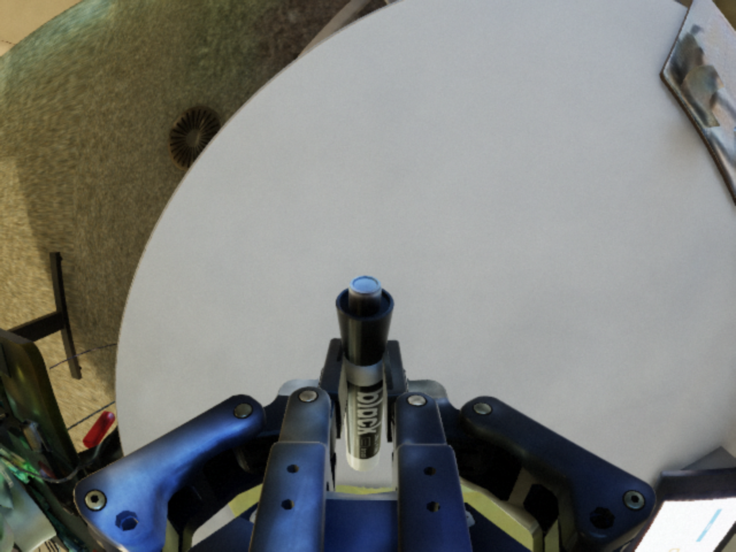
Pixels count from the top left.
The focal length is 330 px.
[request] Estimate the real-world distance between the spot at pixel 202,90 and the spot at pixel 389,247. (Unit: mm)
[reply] Straight-line distance, the spot at pixel 202,90 to the spot at pixel 389,247: 1041 mm.
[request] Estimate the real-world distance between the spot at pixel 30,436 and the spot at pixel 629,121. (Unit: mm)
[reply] Straight-line distance, the spot at pixel 30,436 to the spot at pixel 629,121: 737 mm.
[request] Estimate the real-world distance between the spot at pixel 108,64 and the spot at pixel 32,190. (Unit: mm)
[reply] Straight-line distance, the spot at pixel 108,64 to the spot at pixel 32,190: 745 mm.
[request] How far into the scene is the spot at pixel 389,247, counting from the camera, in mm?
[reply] The estimated depth of the spot at pixel 389,247 from the camera is 222 mm.
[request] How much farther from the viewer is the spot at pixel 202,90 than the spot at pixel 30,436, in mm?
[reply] The range offset of the spot at pixel 202,90 beyond the spot at pixel 30,436 is 641 mm.
